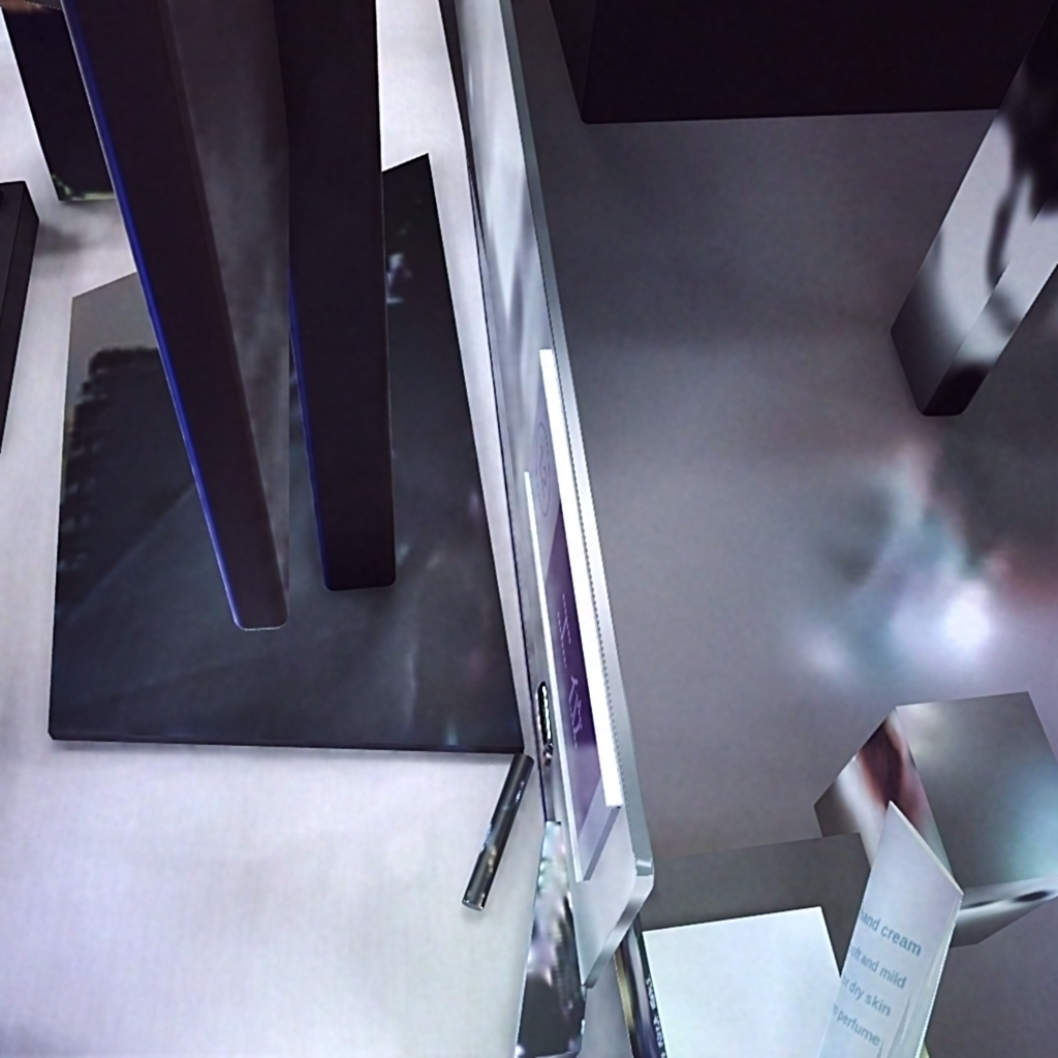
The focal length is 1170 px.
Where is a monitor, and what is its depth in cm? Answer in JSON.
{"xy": [238, 424], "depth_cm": 20.0}
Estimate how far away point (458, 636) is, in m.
0.56
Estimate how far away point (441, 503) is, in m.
0.61
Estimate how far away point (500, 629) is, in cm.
56.9
